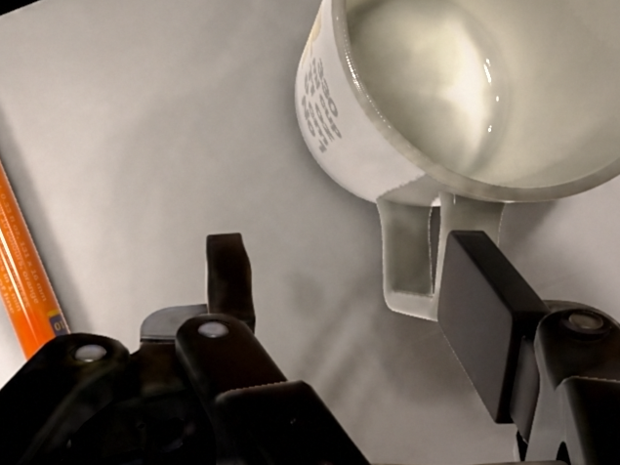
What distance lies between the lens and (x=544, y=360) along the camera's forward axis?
0.126m

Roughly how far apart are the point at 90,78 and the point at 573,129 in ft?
0.508

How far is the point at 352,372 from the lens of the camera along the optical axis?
289 millimetres

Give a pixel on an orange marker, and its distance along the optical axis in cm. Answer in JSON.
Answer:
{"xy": [33, 310], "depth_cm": 25.1}

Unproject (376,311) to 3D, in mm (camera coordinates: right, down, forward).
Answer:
(23, 28, 293)

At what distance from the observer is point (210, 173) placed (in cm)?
28.5

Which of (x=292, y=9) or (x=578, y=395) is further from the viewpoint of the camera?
(x=292, y=9)

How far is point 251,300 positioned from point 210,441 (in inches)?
1.01

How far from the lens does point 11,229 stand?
0.829 feet

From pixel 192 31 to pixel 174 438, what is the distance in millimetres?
195

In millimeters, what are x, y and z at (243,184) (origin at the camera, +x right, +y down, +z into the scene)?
(-23, -17, 287)

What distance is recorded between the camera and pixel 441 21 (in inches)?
11.87

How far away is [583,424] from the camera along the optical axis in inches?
4.00

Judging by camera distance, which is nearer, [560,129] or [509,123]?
[560,129]

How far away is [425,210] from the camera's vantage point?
277 mm

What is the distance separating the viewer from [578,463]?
0.099m

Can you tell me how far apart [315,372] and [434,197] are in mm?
82
